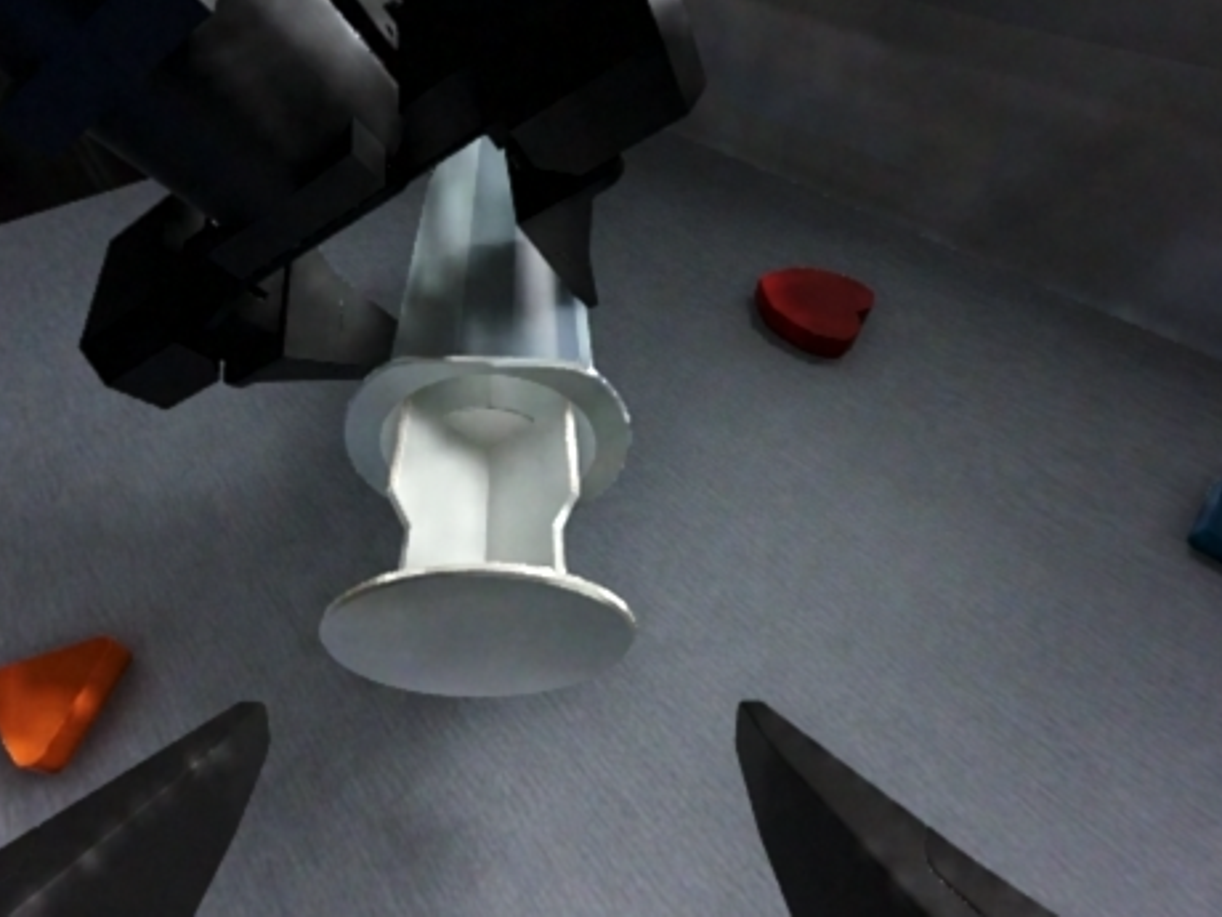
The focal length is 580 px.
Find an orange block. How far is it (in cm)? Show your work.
Position in the image: (51, 713)
Endpoints: (47, 652), (79, 747)
Size in pixels = √((79 − 47)² + (747 − 652)²) = 100 px
Real size ≈ 3.3 cm
Distance = focal length × real size ÷ size in pixels = 580 × 3.3 ÷ 100 = 19.1 cm
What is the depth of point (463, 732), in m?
0.193
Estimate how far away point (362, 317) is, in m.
0.208
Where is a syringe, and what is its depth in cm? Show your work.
Position in the image: (458, 389)
Endpoints: (348, 402), (631, 435)
Size in pixels = √((631 − 348)² + (435 − 402)²) = 285 px
Real size ≈ 8.0 cm
Distance = focal length × real size ÷ size in pixels = 580 × 8.0 ÷ 285 = 16.3 cm
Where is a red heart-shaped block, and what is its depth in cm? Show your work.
Position in the image: (806, 314)
Endpoints: (759, 280), (860, 330)
Size in pixels = √((860 − 759)² + (330 − 280)²) = 113 px
Real size ≈ 6.0 cm
Distance = focal length × real size ÷ size in pixels = 580 × 6.0 ÷ 113 = 30.8 cm
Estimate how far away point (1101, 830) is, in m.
0.175
